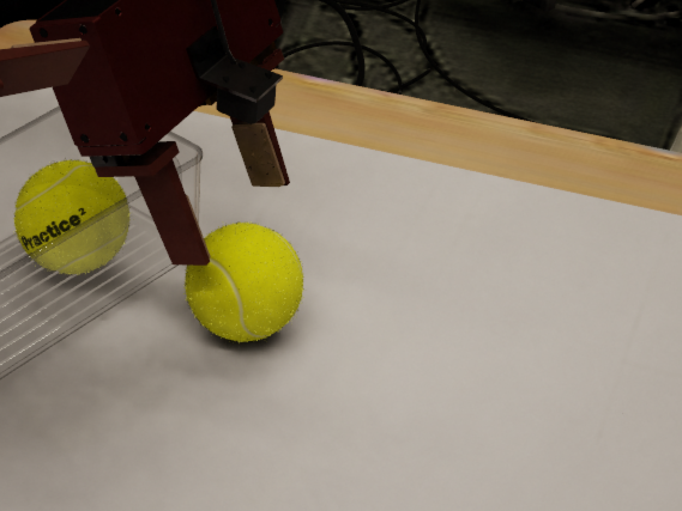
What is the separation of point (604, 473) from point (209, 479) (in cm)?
20.5

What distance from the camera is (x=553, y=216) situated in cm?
111.4

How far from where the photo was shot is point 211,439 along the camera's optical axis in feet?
3.105

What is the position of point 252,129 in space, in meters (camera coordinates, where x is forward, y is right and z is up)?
(0.997, -0.049, 0.070)

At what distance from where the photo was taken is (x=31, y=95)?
3.958 feet

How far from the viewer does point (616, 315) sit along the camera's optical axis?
1.039 metres

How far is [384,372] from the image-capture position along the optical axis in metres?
0.993

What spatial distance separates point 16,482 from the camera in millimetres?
916

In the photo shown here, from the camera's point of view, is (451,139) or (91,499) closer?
(91,499)

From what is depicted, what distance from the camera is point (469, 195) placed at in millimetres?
1129

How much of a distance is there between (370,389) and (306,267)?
0.113 metres

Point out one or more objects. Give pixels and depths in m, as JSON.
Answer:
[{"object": "yellow tennis ball", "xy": [254, 306], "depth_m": 0.970}]

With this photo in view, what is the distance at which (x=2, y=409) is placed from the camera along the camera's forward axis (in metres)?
0.960

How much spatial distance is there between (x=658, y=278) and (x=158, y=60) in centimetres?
34.5

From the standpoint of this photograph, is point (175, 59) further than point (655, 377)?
No

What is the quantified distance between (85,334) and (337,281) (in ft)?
0.497

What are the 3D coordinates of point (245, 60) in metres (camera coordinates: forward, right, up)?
(0.960, -0.051, 0.105)
